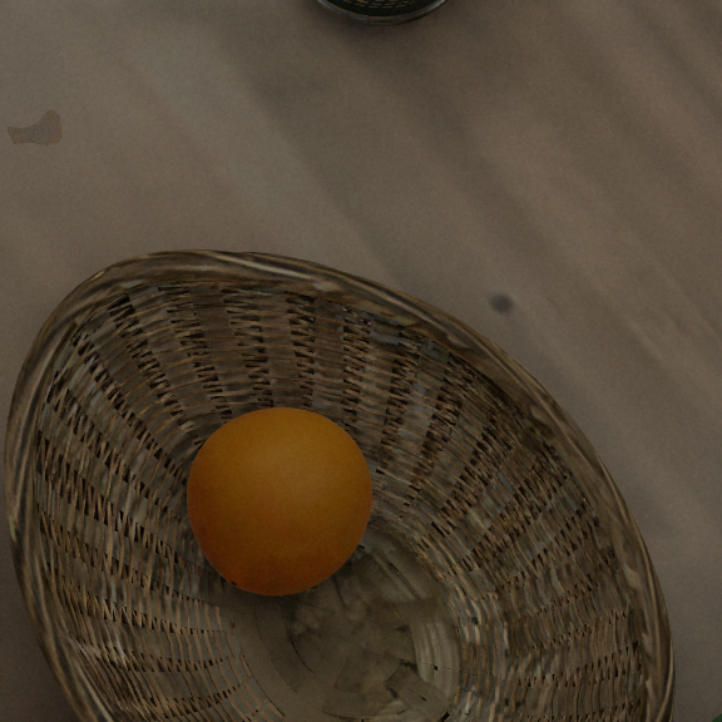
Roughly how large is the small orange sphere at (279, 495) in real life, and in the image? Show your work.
Actual size ≈ 5.8 cm
Edge pixels: (279, 407), (279, 595)
Apparent size = 595 - 407 = 188 px
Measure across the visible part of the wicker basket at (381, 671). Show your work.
Actual size ≈ 18.3 cm
Edge pixels: (4, 485), (616, 485)
Apparent size = 616 - 4 = 612 px
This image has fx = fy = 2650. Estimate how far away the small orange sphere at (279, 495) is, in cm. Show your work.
Depth = focal length * actual size / apparent size = 2650 * 5.8 / 188 = 81.8 cm
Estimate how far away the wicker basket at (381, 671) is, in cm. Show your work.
Depth = focal length * actual size / apparent size = 2650 * 18.3 / 612 = 79.2 cm
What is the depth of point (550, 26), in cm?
93.7
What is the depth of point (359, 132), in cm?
91.7
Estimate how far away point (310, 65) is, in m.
0.924
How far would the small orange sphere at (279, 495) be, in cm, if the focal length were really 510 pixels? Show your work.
Depth = focal length * actual size / apparent size = 510 * 5.8 / 188 = 15.7 cm
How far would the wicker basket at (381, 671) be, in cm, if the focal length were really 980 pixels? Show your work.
Depth = focal length * actual size / apparent size = 980 * 18.3 / 612 = 29.3 cm
